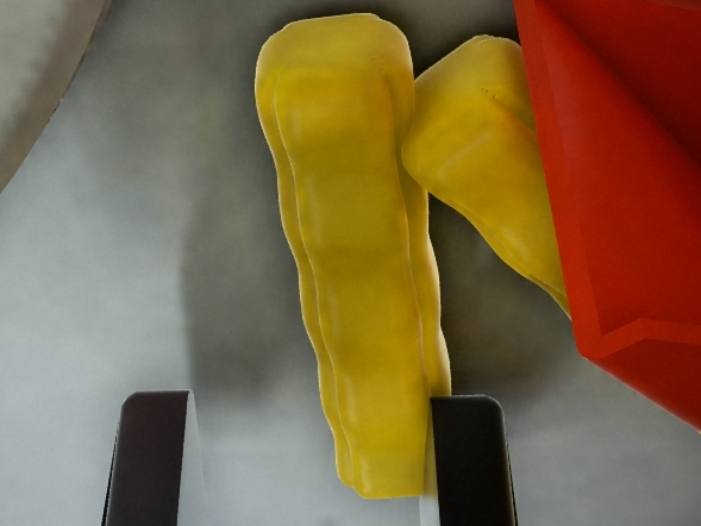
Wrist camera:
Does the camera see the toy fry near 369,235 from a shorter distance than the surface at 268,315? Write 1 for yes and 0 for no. 1
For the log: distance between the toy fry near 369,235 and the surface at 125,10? 0.028 metres
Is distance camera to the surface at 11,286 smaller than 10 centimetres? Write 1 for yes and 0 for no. 0
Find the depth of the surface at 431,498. 0.128 metres.
